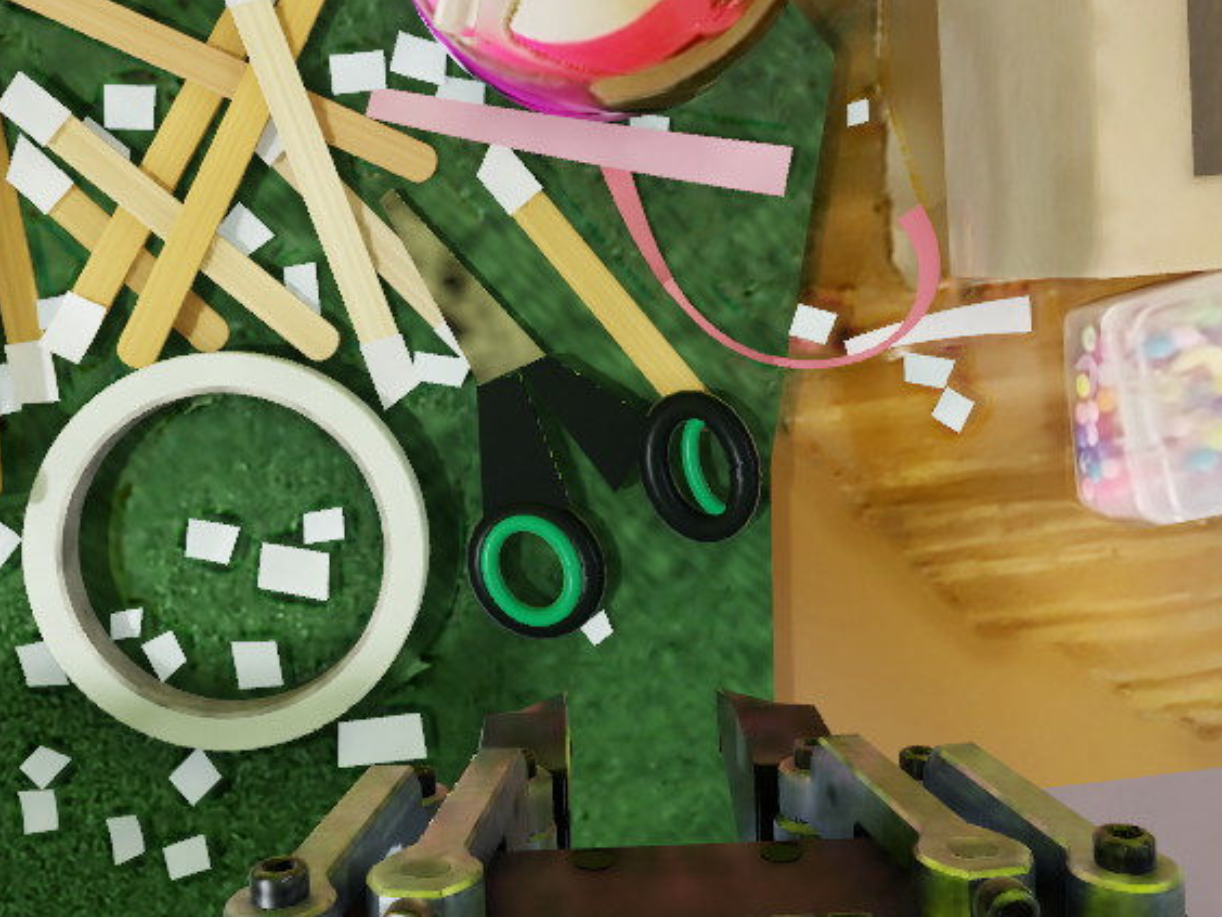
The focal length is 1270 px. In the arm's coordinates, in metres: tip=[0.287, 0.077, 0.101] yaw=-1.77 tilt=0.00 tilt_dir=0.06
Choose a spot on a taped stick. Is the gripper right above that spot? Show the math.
Taped stick: at (263, 55)
Spot straight below the gripper: (621, 604)
Error right in the picture ≈ -0.082 m
Error up in the picture ≈ 0.137 m
Picture right, in the arm's axes = (cos(yaw), sin(yaw)) = (cos(-1.77), sin(-1.77)) = (-0.198, -0.980)
Picture up, in the arm's axes = (-sin(yaw), cos(yaw)) = (0.980, -0.198)
Move = error right × picture right + error up × picture up = -0.082 × (-0.198, -0.980) + 0.137 × (0.980, -0.198) = (0.150, 0.053) m
New position = tip + move = (0.287, 0.077) + (0.150, 0.053) = (0.437, 0.130) m
Distance to move = √(0.150² + 0.053²) = 0.159 m
Lined up (within 0.02 m)? 0.159 ≥ 0.02, so no
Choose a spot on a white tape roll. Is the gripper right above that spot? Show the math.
White tape roll: at (42, 538)
Spot straight below the gripper: (621, 604)
Error right in the picture ≈ -0.139 m
Error up in the picture ≈ 0.023 m
Picture right, in the arm's axes = (cos(yaw), sin(yaw)) = (cos(-1.77), sin(-1.77)) = (-0.198, -0.980)
Picture up, in the arm's axes = (-sin(yaw), cos(yaw)) = (0.980, -0.198)
Move = error right × picture right + error up × picture up = -0.139 × (-0.198, -0.980) + 0.023 × (0.980, -0.198) = (0.050, 0.132) m
New position = tip + move = (0.287, 0.077) + (0.050, 0.132) = (0.337, 0.209) m
Distance to move = √(0.050² + 0.132²) = 0.141 m
Lined up (within 0.02 m)? 0.141 ≥ 0.02, so no
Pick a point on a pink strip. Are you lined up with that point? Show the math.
Pink strip: at (601, 144)
Spot straight below the gripper: (621, 604)
Error right in the picture ≈ -0.002 m
Error up in the picture ≈ 0.114 m
Picture right, in the arm's axes = (cos(yaw), sin(yaw)) = (cos(-1.77), sin(-1.77)) = (-0.198, -0.980)
Picture up, in the arm's axes = (-sin(yaw), cos(yaw)) = (0.980, -0.198)
Move = error right × picture right + error up × picture up = -0.002 × (-0.198, -0.980) + 0.114 × (0.980, -0.198) = (0.112, -0.021) m
New position = tip + move = (0.287, 0.077) + (0.112, -0.021) = (0.399, 0.056) m
Distance to move = √(0.112² + (-0.021)²) = 0.114 m
Lined up (within 0.02 m)? 0.114 ≥ 0.02, so no
